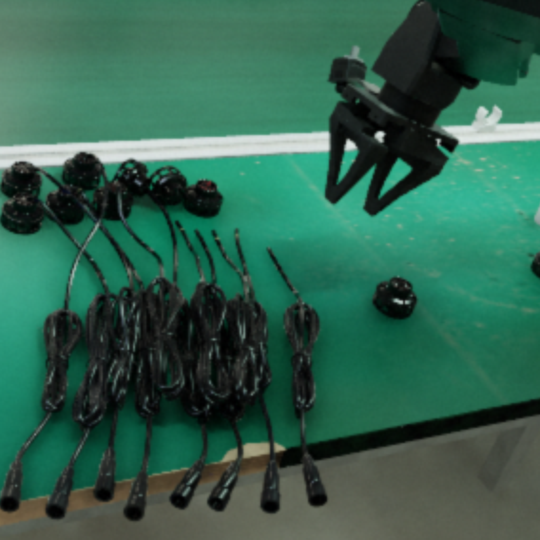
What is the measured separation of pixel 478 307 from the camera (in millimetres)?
1101

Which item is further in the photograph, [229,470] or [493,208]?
[493,208]

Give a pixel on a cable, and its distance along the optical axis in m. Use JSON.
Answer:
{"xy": [301, 373], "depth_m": 0.925}

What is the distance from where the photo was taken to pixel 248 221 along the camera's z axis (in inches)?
43.72

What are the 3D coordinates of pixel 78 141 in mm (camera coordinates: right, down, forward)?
(-200, -134, 1152)

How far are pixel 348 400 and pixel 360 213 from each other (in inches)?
11.61

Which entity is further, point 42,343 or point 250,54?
point 250,54

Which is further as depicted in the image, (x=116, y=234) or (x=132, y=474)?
(x=116, y=234)

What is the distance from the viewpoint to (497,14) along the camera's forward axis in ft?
2.262

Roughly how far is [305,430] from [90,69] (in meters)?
0.583

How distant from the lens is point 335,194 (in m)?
1.020

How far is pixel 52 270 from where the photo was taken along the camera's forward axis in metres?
0.962

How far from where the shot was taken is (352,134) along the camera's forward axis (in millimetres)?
1003

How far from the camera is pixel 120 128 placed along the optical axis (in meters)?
1.197

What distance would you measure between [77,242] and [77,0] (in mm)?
562

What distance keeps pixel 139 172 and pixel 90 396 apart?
0.294m

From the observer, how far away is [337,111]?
3.318ft

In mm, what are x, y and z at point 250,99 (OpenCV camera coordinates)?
(-24, -204, 1333)
